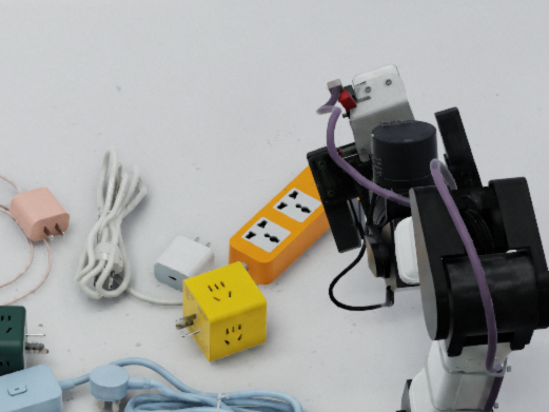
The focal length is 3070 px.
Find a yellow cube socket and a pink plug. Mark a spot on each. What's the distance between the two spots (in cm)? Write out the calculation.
Yellow cube socket: pixel (214, 325), depth ≈ 281.8 cm
Pink plug: pixel (47, 213), depth ≈ 294.6 cm
Difference in the image plane ≈ 19.2 cm
Depth difference = 294.6 - 281.8 = 12.8 cm
Total distance = sqrt(difference in the image plane^2 + depth difference^2) = sqrt(19.2^2 + 12.8^2) = 23.1 cm
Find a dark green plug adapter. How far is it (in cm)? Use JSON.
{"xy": [8, 347], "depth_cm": 279.9}
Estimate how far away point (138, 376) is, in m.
2.848
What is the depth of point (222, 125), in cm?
306.8
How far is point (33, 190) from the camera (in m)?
2.968
